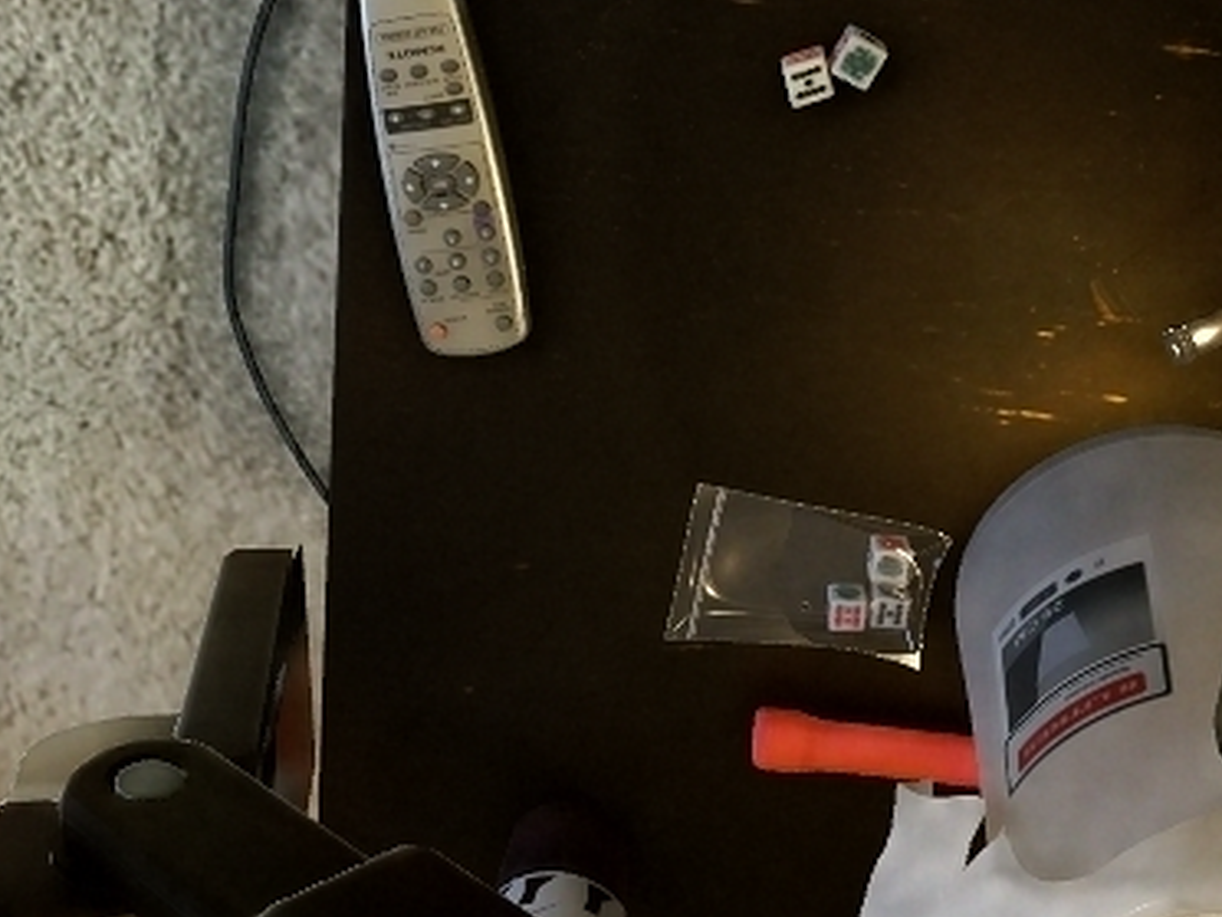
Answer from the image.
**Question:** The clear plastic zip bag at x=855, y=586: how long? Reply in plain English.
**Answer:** I'd guess 11.1 cm.

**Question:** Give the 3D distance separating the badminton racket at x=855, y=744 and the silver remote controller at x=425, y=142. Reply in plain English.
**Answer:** ~33.9 cm

